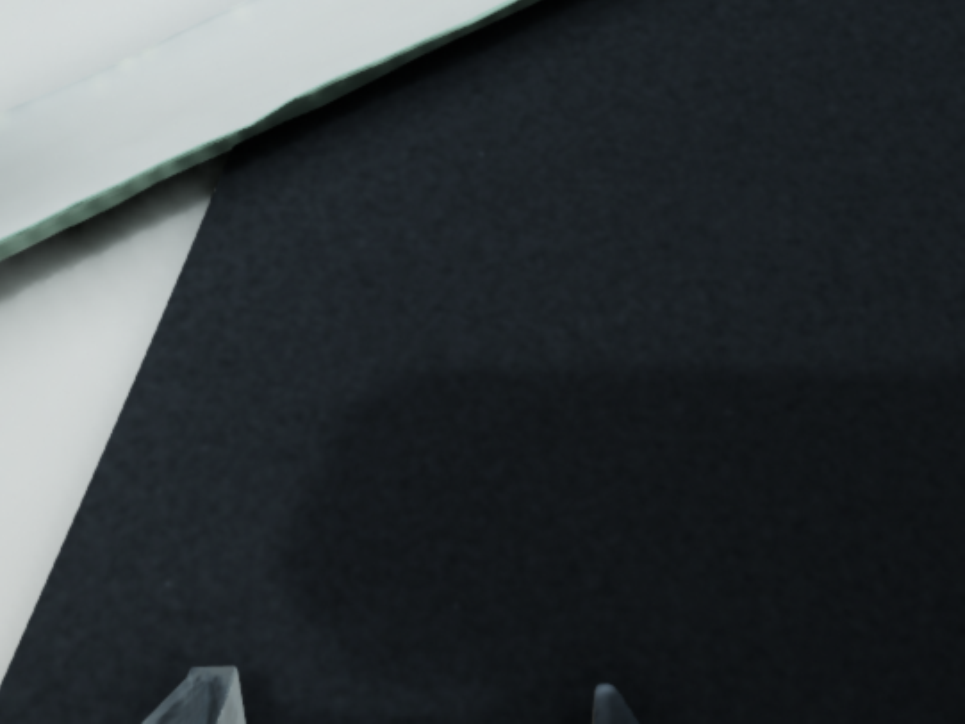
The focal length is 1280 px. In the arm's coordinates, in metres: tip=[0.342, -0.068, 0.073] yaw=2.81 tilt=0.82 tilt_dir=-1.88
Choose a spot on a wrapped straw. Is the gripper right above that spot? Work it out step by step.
Wrapped straw: at (277, 59)
Going straight down, the gripper lands: below the picture
Gap right in the picture ≈ -0.014 m
Gap up in the picture ≈ 0.061 m
Picture right, in the arm's axes = (cos(yaw), sin(yaw)) = (cos(2.81), sin(2.81)) = (-0.946, 0.326)
Picture up, in the arm's axes = (-sin(yaw), cos(yaw)) = (-0.326, -0.946)
Move = gap right × picture right + gap up × picture up = -0.014 × (-0.946, 0.326) + 0.061 × (-0.326, -0.946) = (-0.007, -0.062) m
Goal = tip + move = (0.342, -0.068) + (-0.007, -0.062) = (0.335, -0.130) m
Distance to move = √((-0.007)² + (-0.062)²) = 0.062 m
Lined up (within 0.02 m)? 0.062 ≥ 0.02, so no
